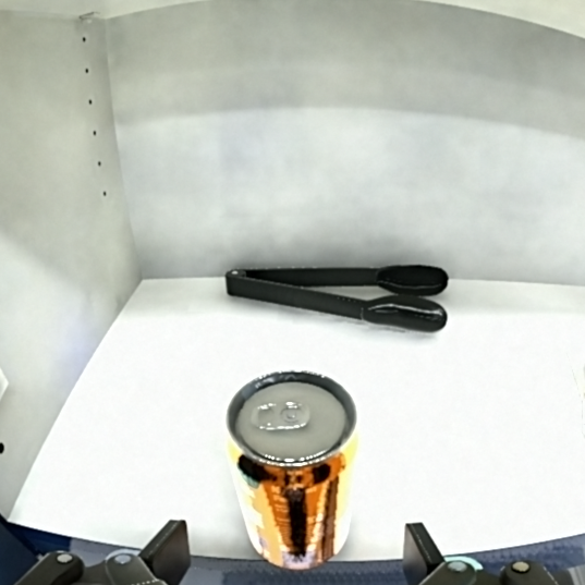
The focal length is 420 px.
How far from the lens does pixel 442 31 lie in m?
0.338

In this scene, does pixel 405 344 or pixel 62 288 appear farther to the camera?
pixel 405 344

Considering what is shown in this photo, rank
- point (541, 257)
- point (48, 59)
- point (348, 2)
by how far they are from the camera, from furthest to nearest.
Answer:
point (541, 257) > point (348, 2) > point (48, 59)

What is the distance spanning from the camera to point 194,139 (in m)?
0.411

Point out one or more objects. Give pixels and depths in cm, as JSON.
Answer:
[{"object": "orange can", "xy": [282, 500], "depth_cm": 15.0}]

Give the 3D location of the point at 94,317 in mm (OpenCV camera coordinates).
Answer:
(-193, 20, 374)

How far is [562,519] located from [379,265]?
1.095 ft

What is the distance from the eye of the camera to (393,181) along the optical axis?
0.423 metres

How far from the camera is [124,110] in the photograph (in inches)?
15.50

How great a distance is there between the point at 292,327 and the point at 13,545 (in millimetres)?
305

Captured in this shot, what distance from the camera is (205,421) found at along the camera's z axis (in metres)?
0.296

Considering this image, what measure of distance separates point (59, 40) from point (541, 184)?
505 millimetres

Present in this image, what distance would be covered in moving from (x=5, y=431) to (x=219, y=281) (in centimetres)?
29.6

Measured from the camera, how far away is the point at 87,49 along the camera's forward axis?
323 millimetres

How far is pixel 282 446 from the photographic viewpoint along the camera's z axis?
152 mm

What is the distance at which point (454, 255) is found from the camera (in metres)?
0.461

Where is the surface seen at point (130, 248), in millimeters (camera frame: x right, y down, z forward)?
(-188, -54, 460)

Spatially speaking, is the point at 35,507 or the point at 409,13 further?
the point at 409,13
